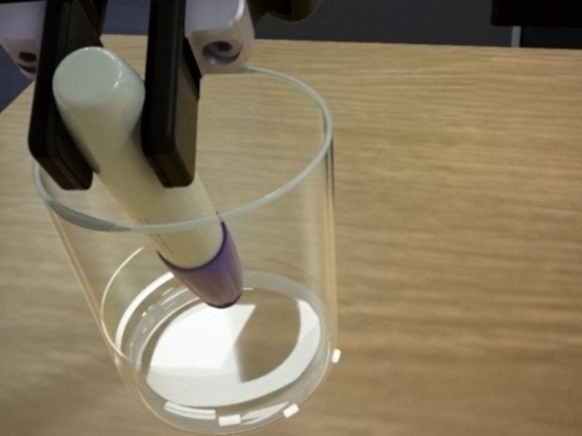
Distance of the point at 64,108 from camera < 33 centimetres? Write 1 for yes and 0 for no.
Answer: 1
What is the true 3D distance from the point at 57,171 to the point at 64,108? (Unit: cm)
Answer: 1.7 centimetres
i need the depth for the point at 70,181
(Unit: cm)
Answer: 16.9 centimetres
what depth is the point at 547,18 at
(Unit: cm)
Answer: 51.3 centimetres
